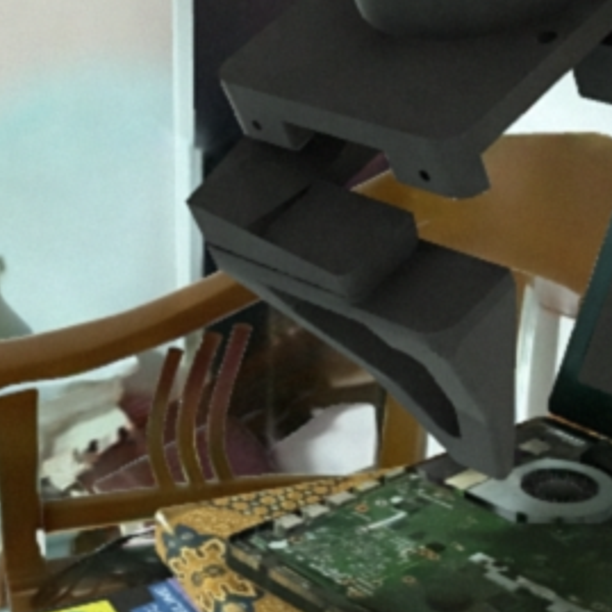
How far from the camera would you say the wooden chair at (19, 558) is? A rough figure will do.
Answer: Estimated at 154 centimetres.
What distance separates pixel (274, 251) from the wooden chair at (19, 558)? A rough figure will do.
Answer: Around 130 centimetres, point to point.
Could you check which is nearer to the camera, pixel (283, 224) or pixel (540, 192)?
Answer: Going with pixel (283, 224).
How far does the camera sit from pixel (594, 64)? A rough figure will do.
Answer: Estimated at 30 centimetres.
